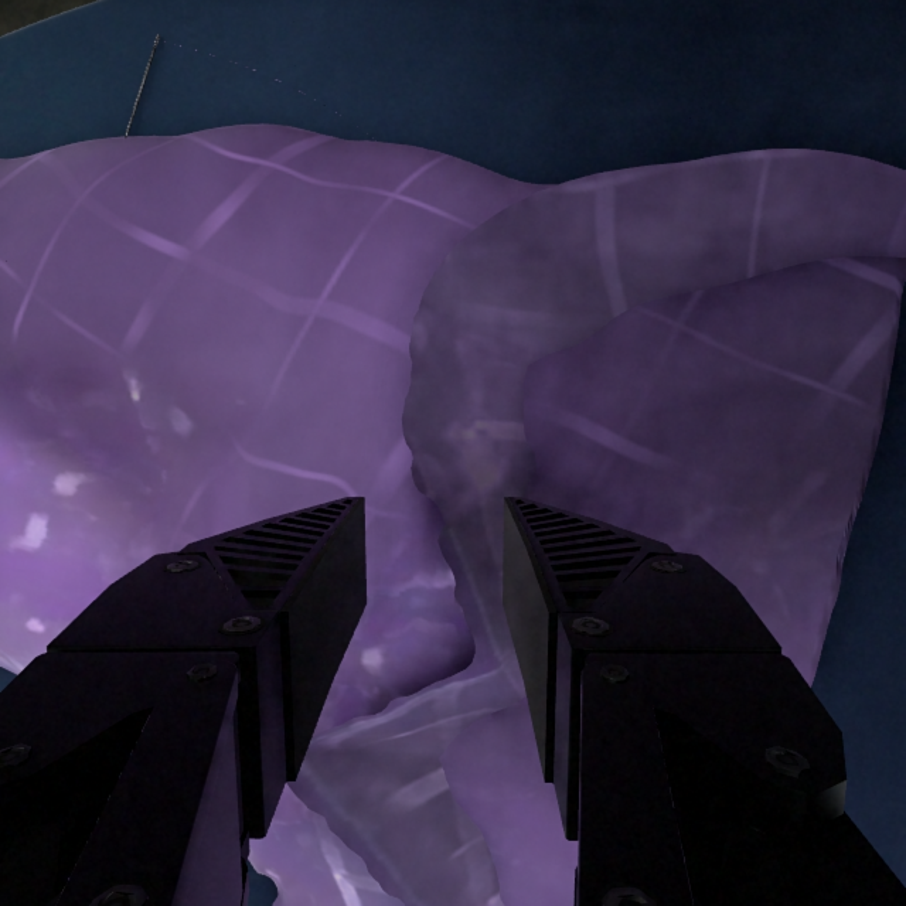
What is the projected distance from the fingertips to pixel (x=777, y=19) along the approach direction? 5cm
How far is it from the fingertips to pixel (x=695, y=477)? 7cm
How far should the hand move laterally to line up with pixel (x=777, y=19)? 10cm to the right
Which direction and how far sideways to align the fingertips with pixel (x=707, y=402)? 7cm to the right
wrist cam says up or down from the gripper's centerline for pixel (x=777, y=19)? Up
What is the projected distance from the fingertips to pixel (x=707, y=402) along the approach direction? 2cm
